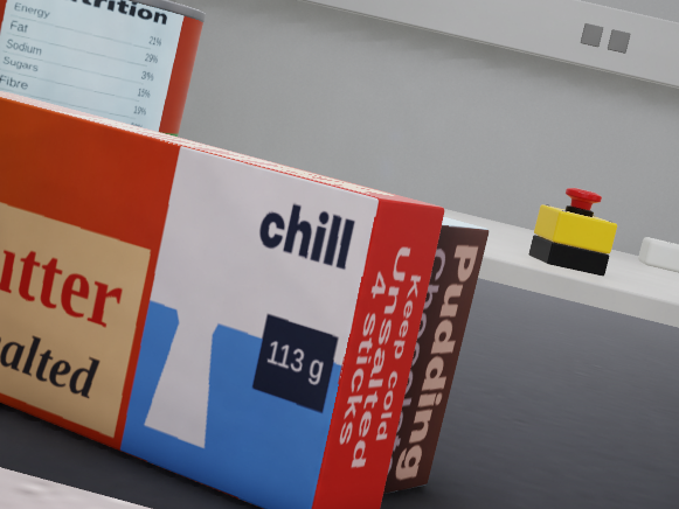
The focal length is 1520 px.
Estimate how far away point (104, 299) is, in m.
0.261
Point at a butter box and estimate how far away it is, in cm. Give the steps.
Pixel: (164, 246)
Edge pixels: (147, 462), (229, 150)
Span in the image = √((229 - 147)² + (462 - 150)²) = 323 px
Actual span ≈ 5.4 cm
Depth = focal length · actual span / span in the image = 1520 · 5.4 / 323 = 25.4 cm
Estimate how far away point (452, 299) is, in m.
0.275
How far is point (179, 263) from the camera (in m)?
0.253
